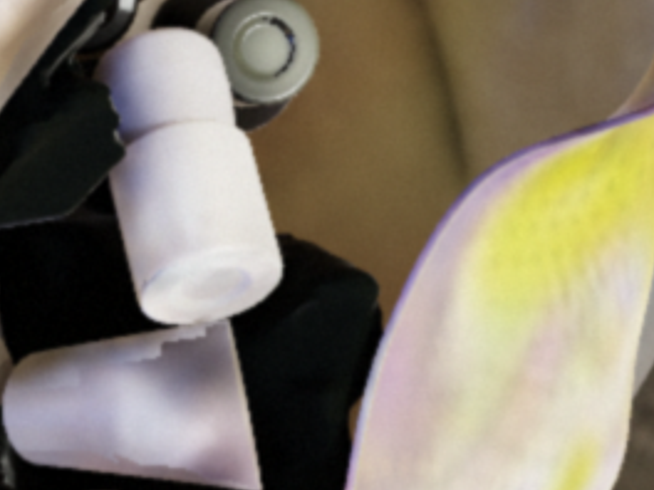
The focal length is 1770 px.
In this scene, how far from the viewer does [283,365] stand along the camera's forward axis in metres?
0.259

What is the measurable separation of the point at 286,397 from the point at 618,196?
0.061m

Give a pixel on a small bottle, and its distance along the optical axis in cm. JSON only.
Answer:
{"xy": [172, 95], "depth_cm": 25.5}

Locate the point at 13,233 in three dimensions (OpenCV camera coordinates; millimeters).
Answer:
(-53, -2, 299)

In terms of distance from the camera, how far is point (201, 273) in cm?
24.9

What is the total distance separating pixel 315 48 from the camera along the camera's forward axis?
28.1 centimetres

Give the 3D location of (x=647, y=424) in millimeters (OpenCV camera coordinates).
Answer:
(228, 128, 1291)

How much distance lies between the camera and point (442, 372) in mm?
261

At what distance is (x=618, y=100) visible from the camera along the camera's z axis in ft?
1.033

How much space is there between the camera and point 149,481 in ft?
0.986

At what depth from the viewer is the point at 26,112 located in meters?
0.237

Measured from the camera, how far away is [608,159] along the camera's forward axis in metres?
0.272

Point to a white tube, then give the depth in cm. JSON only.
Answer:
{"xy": [172, 429], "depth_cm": 25.9}
